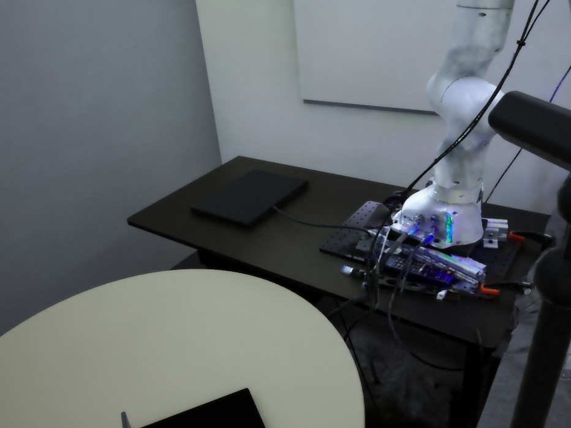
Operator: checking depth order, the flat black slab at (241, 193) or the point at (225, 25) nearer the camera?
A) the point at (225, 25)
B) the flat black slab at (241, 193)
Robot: B)
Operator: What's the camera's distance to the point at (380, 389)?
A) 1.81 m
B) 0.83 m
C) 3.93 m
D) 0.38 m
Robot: A)
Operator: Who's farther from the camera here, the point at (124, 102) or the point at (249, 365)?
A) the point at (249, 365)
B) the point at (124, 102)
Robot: B)
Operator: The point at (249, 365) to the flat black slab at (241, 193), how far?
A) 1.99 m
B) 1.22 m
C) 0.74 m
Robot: C)
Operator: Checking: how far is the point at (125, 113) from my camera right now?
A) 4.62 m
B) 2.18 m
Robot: B)
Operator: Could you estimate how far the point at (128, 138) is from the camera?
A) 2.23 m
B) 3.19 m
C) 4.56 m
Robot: A)
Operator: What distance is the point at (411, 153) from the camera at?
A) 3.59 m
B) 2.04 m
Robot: B)
